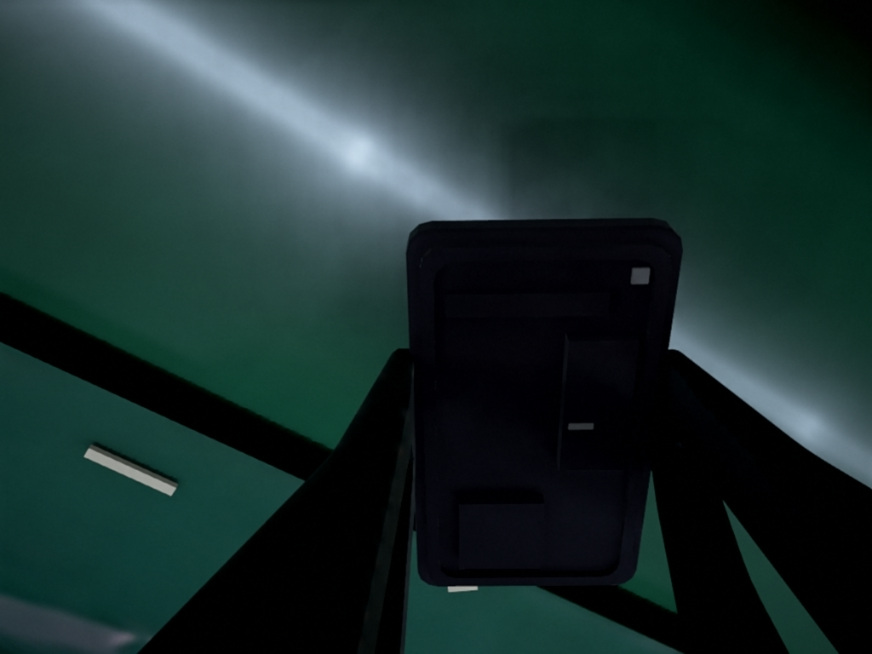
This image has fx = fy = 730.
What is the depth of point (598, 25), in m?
0.133
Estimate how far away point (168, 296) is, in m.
0.158
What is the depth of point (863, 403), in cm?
17.6
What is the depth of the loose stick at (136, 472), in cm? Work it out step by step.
Physical size ≈ 2.0 cm
Endpoints: (87, 450), (174, 490)
Size in pixels = √((174 − 87)² + (490 − 450)²) = 96 px
Depth = focal length × physical size / size in pixels = 730 × 2.0 / 96 = 15.2 cm
